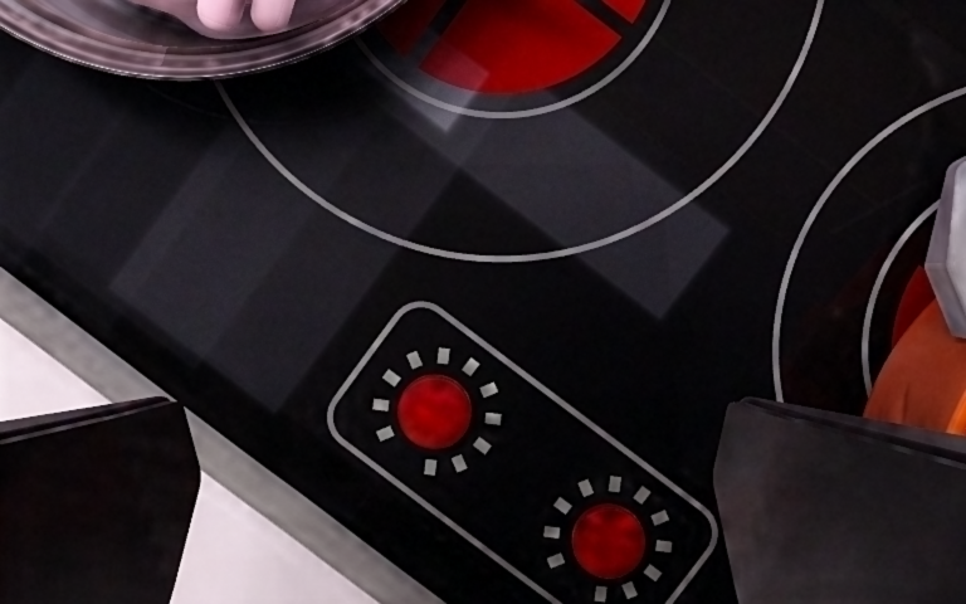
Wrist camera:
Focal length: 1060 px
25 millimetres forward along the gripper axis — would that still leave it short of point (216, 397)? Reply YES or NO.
YES.
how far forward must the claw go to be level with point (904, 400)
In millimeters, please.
Point (904, 400): 34 millimetres.
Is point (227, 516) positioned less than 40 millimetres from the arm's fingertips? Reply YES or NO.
NO.
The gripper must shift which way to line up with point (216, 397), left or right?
Left, that's it.
